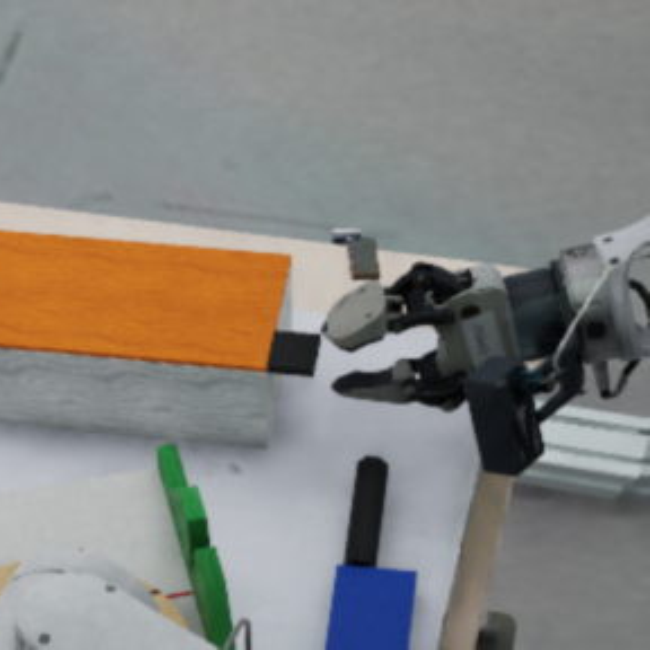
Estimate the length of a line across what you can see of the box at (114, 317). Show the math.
Real span: about 13.6 cm
Edge pixels: (104, 432), (121, 239)
Span in pixels = sqrt((121 - 104)^2 + (432 - 239)^2) = 194 px
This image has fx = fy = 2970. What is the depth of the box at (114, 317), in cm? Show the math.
Depth = focal length * real span / span in pixels = 2970 * 13.6 / 194 = 208.2 cm
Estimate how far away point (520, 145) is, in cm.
324.8
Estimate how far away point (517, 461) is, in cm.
181.4
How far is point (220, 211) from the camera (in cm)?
318.7
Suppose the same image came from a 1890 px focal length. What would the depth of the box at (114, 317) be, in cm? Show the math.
Depth = focal length * real span / span in pixels = 1890 * 13.6 / 194 = 132.5 cm
